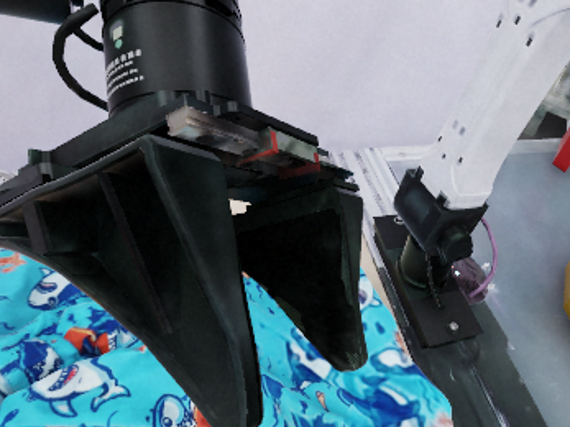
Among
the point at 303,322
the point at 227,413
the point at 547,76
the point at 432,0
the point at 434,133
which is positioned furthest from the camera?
the point at 434,133

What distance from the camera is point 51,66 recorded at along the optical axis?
1.832 ft

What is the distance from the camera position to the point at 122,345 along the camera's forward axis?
1.301 ft

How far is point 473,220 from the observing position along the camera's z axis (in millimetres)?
373

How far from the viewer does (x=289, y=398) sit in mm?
341

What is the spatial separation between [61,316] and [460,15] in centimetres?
62.0

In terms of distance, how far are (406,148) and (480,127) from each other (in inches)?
16.38

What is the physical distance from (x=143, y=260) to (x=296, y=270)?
0.07m

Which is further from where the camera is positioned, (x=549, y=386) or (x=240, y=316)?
(x=549, y=386)

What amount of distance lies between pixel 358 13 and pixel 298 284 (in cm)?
48.9

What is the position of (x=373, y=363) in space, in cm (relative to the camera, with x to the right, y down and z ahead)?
(9.0, 14.9, 37.8)

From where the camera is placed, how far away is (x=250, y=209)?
0.20 meters

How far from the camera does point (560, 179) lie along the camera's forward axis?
0.66 metres

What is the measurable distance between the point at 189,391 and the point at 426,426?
28.6 centimetres

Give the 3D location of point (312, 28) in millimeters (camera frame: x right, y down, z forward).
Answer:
(45, -250, 554)

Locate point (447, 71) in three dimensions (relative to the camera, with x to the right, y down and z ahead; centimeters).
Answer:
(27.0, -23.2, 62.0)

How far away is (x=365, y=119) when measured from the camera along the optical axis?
665mm

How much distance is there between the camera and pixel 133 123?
0.14 metres

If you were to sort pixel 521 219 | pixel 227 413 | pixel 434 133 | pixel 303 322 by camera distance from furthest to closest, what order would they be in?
pixel 434 133 > pixel 521 219 > pixel 303 322 > pixel 227 413

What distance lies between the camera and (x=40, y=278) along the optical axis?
451mm

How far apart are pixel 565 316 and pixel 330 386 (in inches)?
13.05

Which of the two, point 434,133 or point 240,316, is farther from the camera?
point 434,133
